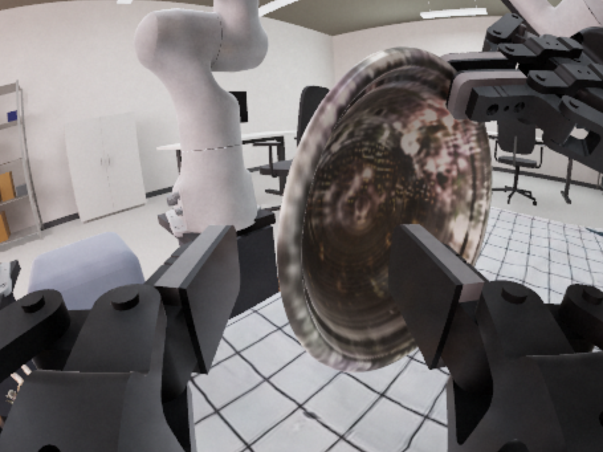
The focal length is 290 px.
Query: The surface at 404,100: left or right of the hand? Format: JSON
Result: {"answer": "right"}
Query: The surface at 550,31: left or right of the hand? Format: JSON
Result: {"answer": "right"}
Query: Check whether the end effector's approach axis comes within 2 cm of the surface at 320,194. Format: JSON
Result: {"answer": true}
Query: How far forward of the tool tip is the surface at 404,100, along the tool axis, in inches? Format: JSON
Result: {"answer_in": 2.0}
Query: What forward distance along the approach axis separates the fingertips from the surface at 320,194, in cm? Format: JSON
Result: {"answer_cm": 4.8}
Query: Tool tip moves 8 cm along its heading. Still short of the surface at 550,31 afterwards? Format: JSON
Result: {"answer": true}
